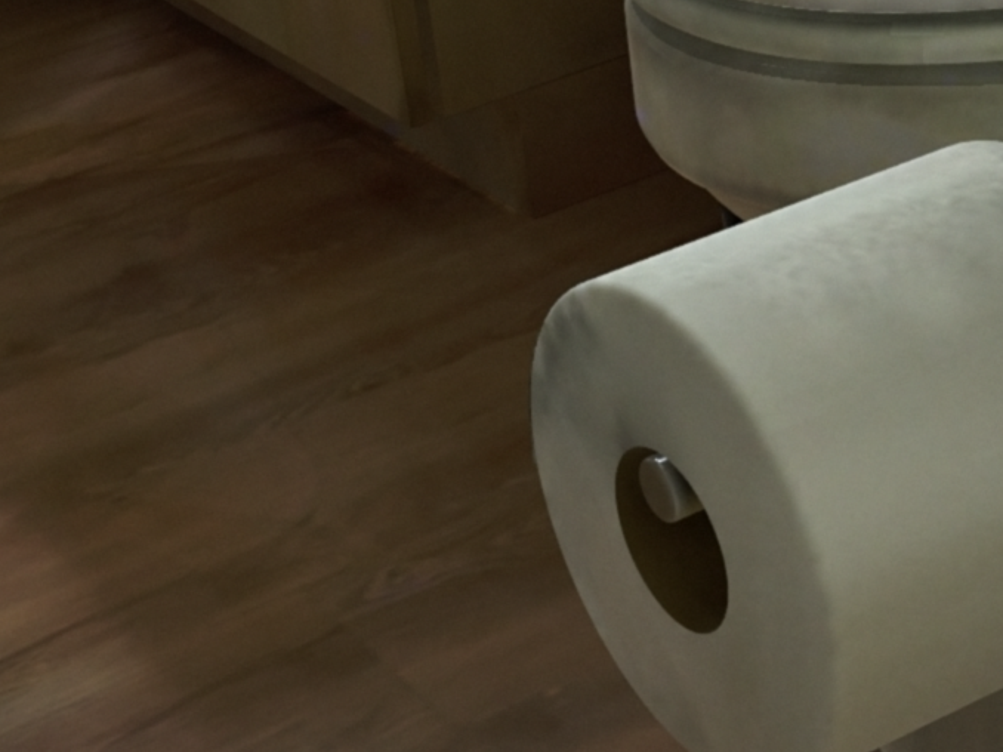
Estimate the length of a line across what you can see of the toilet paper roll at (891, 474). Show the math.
Actual span ≈ 11.3 cm
Endpoints: (766, 214), (995, 691)
Span in the image = √((995 - 766)² + (691 - 214)²) = 529 px
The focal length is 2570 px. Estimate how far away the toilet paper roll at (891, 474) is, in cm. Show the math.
Distance from the camera = focal length × actual span / span in the image = 2570 × 11.3 / 529 = 54.9 cm
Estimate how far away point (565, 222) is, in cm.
185.9
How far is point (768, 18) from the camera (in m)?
0.962
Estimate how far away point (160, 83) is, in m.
2.204
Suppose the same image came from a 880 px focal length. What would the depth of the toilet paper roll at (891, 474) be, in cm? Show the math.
Distance from the camera = focal length × actual span / span in the image = 880 × 11.3 / 529 = 18.8 cm
